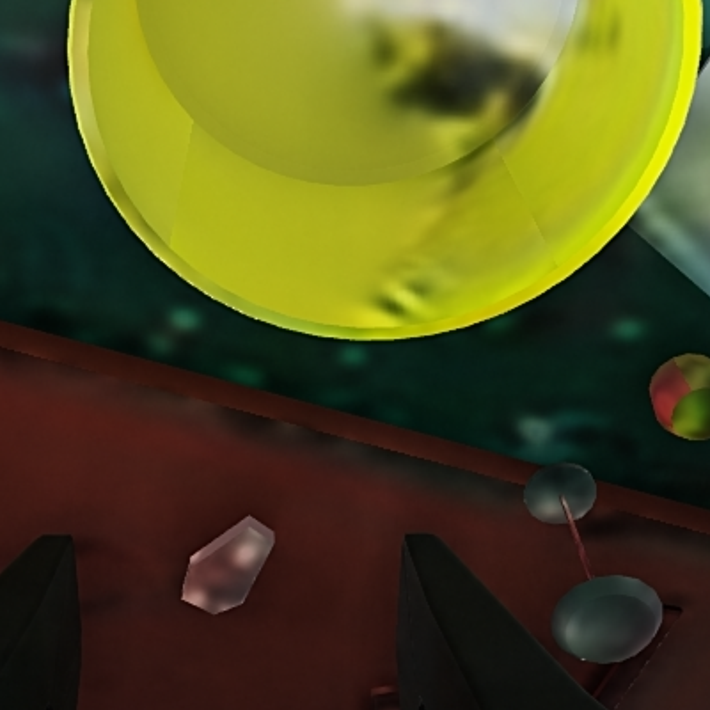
Compared with the fingertips, the small yellow container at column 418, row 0 sits off to the side by 0.6 in right.
In the end effector frame, the vertical misalignment between the approach axis and the small yellow container is 2.0 in up.
The forward offset of the small yellow container from the gripper's fingertips along the approach axis is 0.4 in.
In the pointing direction, the distance still to close between the jaws and the point at column 157, row 547 is 0.3 in.
The lateral offset of the point at column 157, row 547 from the gripper fingertips is 0.3 in left.
